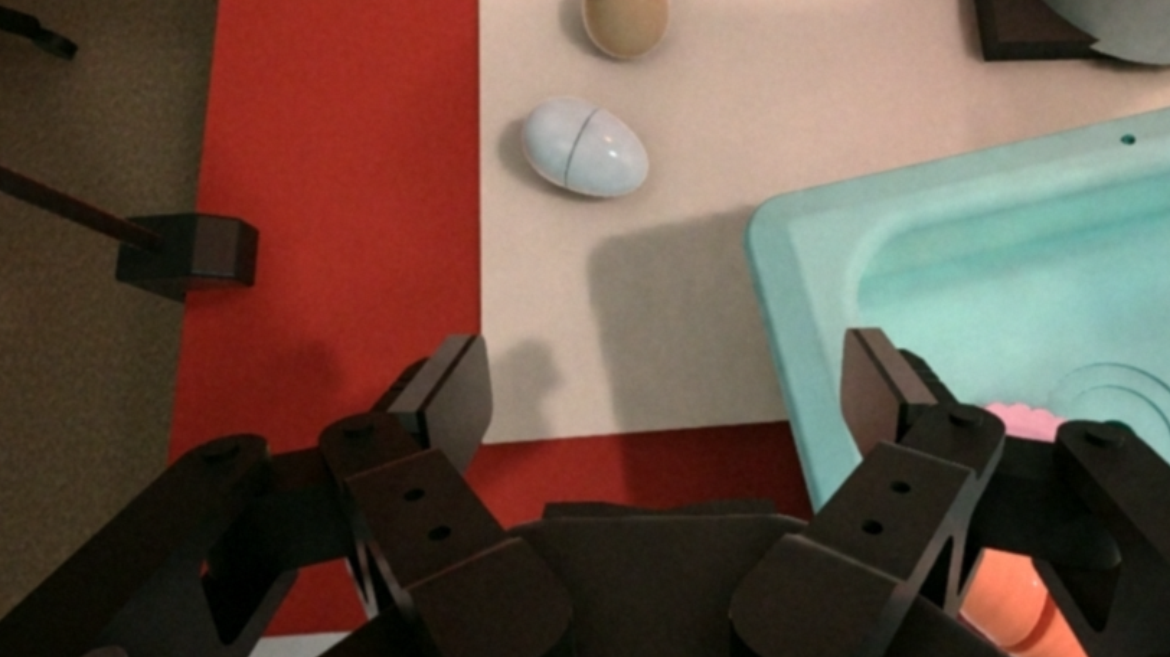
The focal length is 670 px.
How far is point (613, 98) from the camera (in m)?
0.339
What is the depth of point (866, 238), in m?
0.205
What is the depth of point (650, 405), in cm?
30.0
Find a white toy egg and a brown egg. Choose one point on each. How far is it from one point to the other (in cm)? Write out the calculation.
White toy egg: at (598, 144), depth ≈ 29.1 cm
Brown egg: at (640, 16), depth ≈ 31.5 cm
Gap in the image plane ≈ 6.8 cm
Depth gap = 31.5 − 29.1 = 2.4 cm
Total distance = √(gap in the image plane² + depth gap²) = √(6.8² + 2.4²) = 7.2 cm
